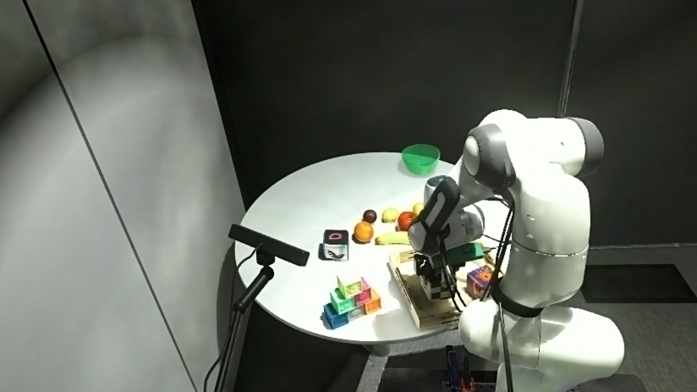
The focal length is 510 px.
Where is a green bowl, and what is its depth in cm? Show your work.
Pixel: (427, 160)
Edge pixels: (402, 160), (439, 160)
Apparent size = 439 - 402 = 37 px
Physical size: about 15.4 cm
Depth = focal length * physical size / apparent size = 510 * 15.4 / 37 = 212.3 cm
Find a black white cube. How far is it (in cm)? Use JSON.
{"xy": [331, 240], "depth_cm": 168.1}
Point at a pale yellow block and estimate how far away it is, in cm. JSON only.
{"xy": [348, 288], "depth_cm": 141.7}
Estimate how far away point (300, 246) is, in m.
1.80
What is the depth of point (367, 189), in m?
2.01
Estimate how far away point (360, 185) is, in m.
2.04
